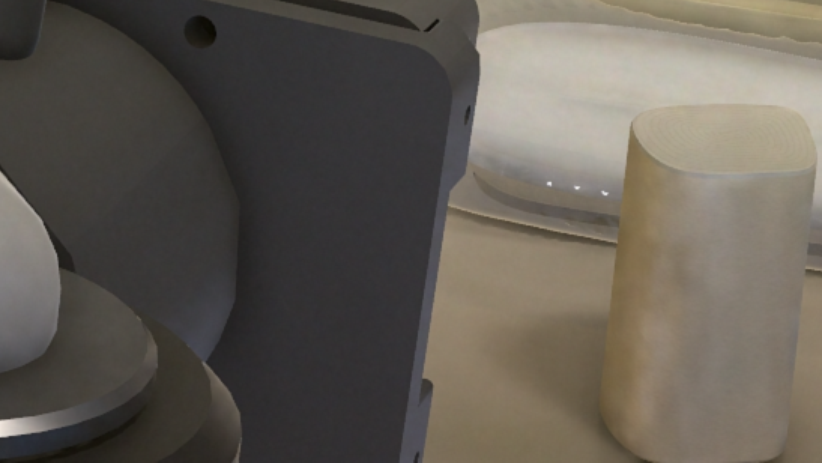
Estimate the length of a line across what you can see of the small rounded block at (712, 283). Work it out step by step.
Actual size ≈ 5.8 cm
Endpoints: (613, 272), (802, 293)
Size in the image = √((802 - 613)² + (293 - 272)²) = 190 px
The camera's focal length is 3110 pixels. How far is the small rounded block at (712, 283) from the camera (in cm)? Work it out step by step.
Distance from the camera = focal length × actual size / size in the image = 3110 × 5.8 / 190 = 94.9 cm
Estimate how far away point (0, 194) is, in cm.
26.6
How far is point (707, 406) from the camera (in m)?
0.925
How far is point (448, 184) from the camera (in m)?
0.364
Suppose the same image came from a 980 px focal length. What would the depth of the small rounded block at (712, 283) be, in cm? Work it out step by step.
Distance from the camera = focal length × actual size / size in the image = 980 × 5.8 / 190 = 29.9 cm
